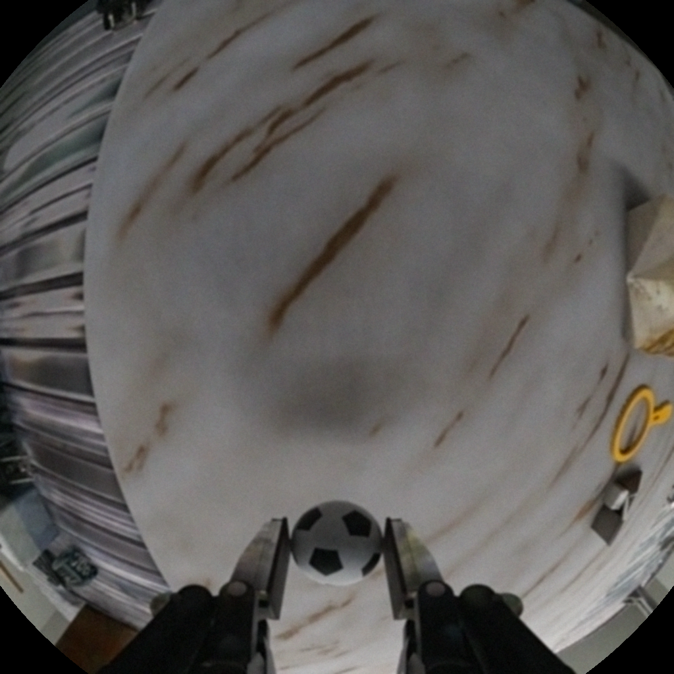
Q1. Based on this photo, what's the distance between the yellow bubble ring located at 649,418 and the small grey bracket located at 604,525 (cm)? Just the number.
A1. 10.0

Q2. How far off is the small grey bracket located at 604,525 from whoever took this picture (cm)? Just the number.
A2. 13.3

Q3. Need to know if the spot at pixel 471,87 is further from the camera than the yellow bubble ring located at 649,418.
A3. No.

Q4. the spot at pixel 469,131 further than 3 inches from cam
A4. Yes.

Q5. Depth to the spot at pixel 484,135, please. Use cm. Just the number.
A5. 11.1

